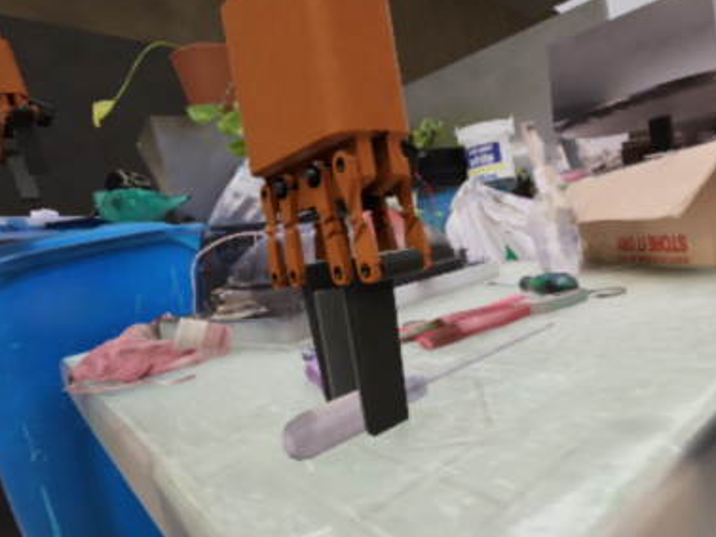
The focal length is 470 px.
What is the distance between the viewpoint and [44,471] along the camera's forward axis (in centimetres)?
83.3

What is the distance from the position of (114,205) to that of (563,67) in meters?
1.233

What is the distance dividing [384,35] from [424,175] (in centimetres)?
147.0

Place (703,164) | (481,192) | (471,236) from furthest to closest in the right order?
1. (471,236)
2. (481,192)
3. (703,164)

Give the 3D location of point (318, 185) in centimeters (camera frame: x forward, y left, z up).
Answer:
(19.4, 1.6, 3.4)

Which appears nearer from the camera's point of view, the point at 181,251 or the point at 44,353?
the point at 44,353

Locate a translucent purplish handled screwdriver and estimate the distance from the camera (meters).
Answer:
[314, 425], 0.196 meters

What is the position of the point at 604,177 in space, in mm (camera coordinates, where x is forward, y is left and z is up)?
(686, -384, 141)

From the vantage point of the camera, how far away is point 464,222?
1.222m

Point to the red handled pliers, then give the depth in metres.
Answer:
[475, 319], 0.401 metres

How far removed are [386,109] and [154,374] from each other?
0.419 metres

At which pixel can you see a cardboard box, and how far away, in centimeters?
[675,200], 46.2 centimeters

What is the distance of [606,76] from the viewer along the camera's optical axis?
4.036 feet

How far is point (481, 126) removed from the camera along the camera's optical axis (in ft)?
4.766

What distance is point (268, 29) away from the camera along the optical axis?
198 mm

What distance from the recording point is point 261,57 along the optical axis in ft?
0.679

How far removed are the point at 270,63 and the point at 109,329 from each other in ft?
2.518

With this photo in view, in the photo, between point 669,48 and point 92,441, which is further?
point 669,48

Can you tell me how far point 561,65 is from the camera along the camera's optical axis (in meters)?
1.317

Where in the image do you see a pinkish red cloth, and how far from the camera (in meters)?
[124,359], 0.554 meters

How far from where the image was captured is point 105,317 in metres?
0.840
